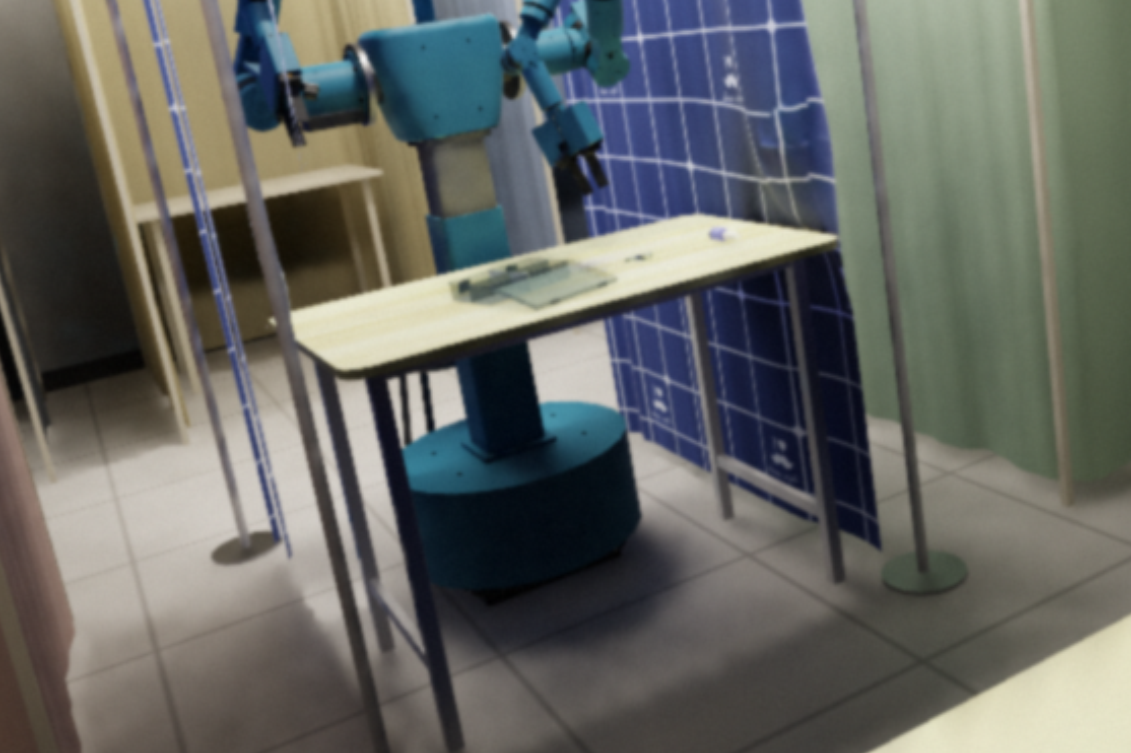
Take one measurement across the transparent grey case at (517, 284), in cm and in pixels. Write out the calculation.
Real size ~ 31.2 cm
Endpoints: (448, 284), (606, 284)
Size in the image = 606 - 448 = 158 px
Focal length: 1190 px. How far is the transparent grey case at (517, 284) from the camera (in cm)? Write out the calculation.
Distance from the camera = focal length * real size / size in the image = 1190 * 31.2 / 158 = 235.0 cm
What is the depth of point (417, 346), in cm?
198.2
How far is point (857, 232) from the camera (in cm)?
318.6
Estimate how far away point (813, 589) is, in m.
2.501
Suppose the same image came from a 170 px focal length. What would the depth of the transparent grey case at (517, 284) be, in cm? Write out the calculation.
Distance from the camera = focal length * real size / size in the image = 170 * 31.2 / 158 = 33.6 cm
